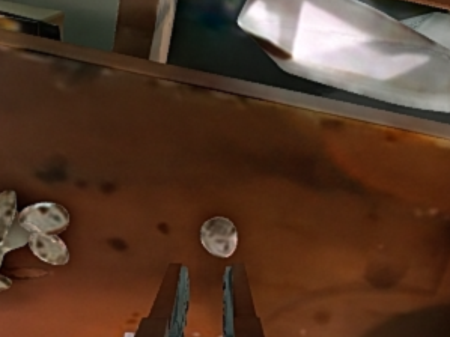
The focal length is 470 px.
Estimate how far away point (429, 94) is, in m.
0.241
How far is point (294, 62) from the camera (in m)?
0.246
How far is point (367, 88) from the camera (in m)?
0.242
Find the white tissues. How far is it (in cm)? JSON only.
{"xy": [383, 53], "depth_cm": 24.0}
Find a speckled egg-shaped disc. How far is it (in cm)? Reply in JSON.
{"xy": [225, 232], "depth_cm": 18.1}
